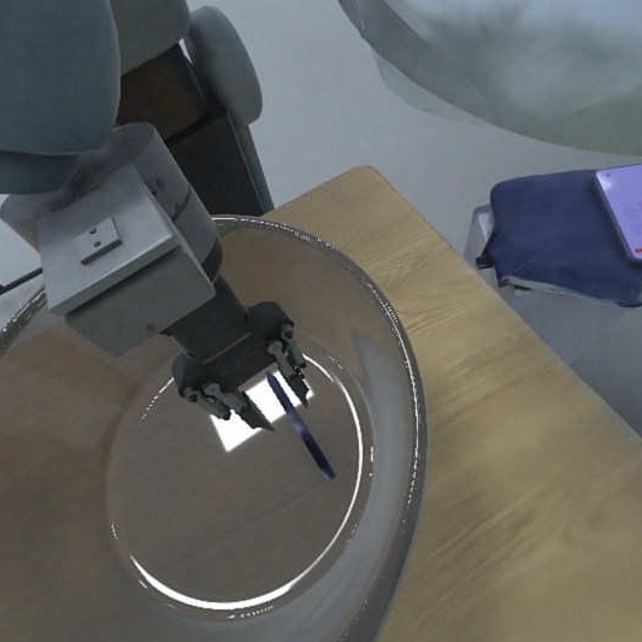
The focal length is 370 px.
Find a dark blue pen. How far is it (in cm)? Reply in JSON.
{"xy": [321, 460], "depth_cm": 36.1}
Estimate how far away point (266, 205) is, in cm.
73.1
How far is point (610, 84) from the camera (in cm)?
11.7
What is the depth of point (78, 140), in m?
0.132
